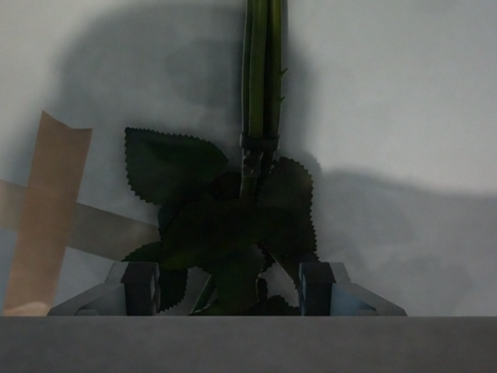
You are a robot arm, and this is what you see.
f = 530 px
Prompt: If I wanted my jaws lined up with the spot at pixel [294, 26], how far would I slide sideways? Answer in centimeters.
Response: right: 2.7 cm

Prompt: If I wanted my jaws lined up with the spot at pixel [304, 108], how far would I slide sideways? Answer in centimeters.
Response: right: 3.3 cm

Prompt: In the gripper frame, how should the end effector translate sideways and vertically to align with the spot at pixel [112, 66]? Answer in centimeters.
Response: left: 5.2 cm, then up: 6.5 cm

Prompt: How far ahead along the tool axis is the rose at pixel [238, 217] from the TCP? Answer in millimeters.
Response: ~39 mm

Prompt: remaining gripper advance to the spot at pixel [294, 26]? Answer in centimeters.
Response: ~7.2 cm

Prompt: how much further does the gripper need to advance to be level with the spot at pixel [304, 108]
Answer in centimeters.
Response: ~7.3 cm

